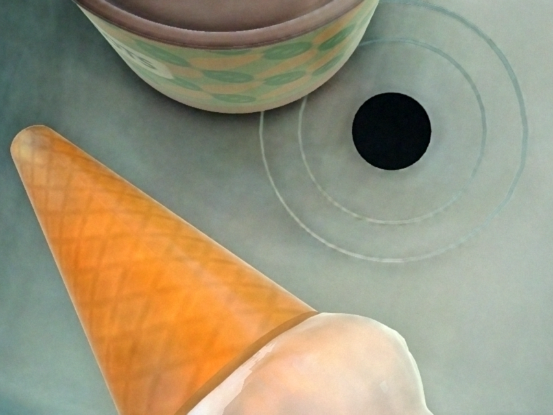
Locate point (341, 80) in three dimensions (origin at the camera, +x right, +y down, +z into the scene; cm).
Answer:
(1.5, -2.9, 15.4)

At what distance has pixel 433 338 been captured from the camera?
0.488 feet

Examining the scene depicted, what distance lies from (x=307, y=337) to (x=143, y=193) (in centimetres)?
3.7

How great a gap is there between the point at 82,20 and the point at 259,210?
0.06 metres

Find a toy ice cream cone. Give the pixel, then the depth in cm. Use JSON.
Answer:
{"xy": [199, 336], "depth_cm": 7.9}

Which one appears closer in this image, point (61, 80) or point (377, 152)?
point (61, 80)

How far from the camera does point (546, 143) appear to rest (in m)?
0.15

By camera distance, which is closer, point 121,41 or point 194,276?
point 194,276

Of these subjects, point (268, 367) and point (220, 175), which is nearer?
point (268, 367)

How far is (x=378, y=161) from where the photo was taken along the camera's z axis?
6.92 inches

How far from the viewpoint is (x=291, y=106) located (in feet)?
0.50

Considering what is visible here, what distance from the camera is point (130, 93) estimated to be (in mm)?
151

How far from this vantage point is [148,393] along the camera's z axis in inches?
3.13

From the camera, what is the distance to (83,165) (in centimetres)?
10.0

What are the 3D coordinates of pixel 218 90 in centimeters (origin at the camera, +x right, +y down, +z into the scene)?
(-1.1, -2.2, 12.5)

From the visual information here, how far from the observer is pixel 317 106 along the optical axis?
154 millimetres

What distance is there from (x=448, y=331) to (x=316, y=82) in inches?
2.43

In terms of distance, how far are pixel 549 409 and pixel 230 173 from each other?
87 mm
